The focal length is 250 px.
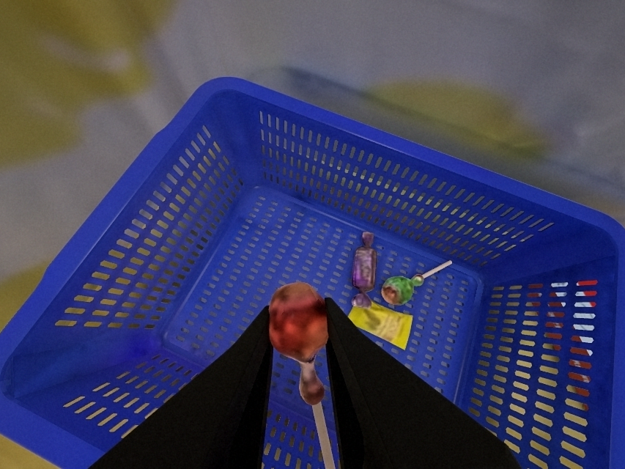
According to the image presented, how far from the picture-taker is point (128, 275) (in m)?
0.186

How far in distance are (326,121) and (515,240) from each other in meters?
0.190

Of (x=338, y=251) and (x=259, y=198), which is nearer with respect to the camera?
(x=338, y=251)

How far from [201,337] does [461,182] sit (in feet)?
0.876

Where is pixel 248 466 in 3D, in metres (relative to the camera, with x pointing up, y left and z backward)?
(-0.070, 0.020, -0.075)

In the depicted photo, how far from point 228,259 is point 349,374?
8.99 inches

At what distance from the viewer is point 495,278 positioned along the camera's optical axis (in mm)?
248

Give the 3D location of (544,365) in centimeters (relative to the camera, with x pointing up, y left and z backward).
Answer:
(-9.5, -16.8, -17.8)

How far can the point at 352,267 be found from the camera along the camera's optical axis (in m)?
0.264

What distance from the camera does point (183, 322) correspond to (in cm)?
24.1

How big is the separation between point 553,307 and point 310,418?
218 millimetres

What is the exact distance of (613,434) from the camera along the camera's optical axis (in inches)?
5.30

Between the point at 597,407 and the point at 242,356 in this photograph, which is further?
the point at 597,407

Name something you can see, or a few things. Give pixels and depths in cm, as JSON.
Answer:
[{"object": "yellow wrapped candy", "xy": [374, 322], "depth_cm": 24.1}, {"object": "purple wrapped candy", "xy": [365, 272], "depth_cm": 24.6}, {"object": "red lollipop", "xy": [302, 330], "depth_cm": 9.1}, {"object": "blue plastic basket", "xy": [59, 362], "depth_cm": 15.6}, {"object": "green lollipop", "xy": [399, 288], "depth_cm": 23.5}]

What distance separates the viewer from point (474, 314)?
0.830 feet

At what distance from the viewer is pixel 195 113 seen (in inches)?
7.59

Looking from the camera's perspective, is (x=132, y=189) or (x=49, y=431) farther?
(x=132, y=189)

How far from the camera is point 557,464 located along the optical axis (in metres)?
0.149
